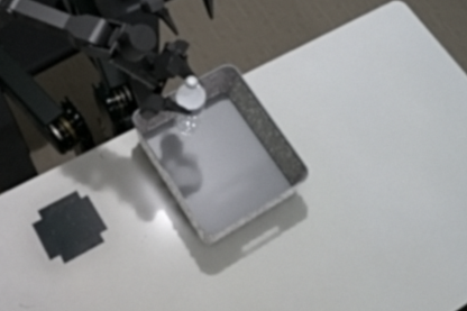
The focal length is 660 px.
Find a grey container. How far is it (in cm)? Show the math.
Position in the image: (212, 180)
Opposite edges: (166, 183), (271, 116)
Apparent size = √((271 - 166)² + (183 - 116)²) = 125 px
Physical size ≈ 29.8 cm
Distance from the camera = focal length · physical size / apparent size = 660 · 29.8 / 125 = 157.3 cm
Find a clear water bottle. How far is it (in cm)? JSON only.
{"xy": [192, 121], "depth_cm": 146.9}
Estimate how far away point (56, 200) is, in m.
1.580
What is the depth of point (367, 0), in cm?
291.0
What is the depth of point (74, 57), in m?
2.705
